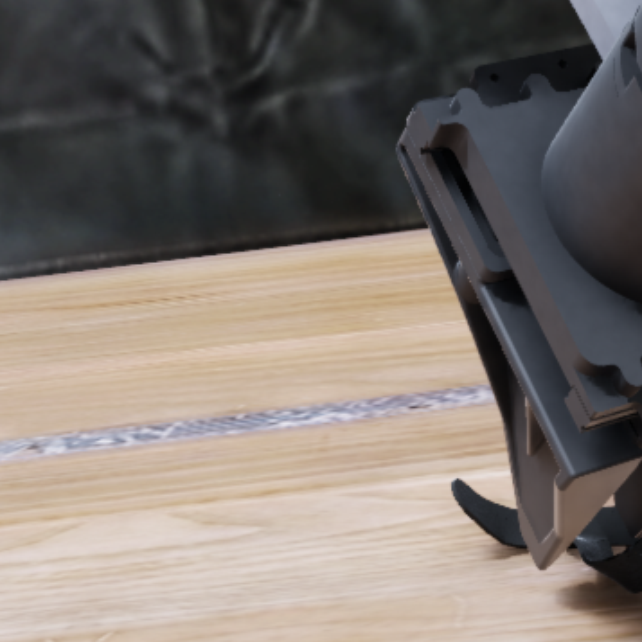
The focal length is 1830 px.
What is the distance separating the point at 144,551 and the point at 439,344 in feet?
0.656

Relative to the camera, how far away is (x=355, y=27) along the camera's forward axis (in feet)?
2.933

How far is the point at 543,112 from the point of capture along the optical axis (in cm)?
43.8

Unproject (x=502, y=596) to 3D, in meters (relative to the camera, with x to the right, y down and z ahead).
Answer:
(0.050, 0.075, 0.507)

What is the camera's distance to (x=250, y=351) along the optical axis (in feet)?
2.495

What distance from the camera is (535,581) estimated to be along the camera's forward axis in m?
0.513

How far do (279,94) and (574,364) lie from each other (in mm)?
512

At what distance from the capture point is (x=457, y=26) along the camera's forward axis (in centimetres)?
89.6

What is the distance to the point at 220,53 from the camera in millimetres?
895

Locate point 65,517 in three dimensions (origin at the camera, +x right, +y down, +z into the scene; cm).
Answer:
(-8.4, 6.4, 61.0)

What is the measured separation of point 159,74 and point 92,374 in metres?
0.200

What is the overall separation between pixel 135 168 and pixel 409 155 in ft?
1.541

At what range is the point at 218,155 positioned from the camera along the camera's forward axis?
35.85 inches

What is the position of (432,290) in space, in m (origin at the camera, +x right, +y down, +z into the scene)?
(0.049, -0.014, 0.811)

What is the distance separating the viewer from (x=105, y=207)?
3.027 ft

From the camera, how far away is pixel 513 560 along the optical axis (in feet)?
1.733
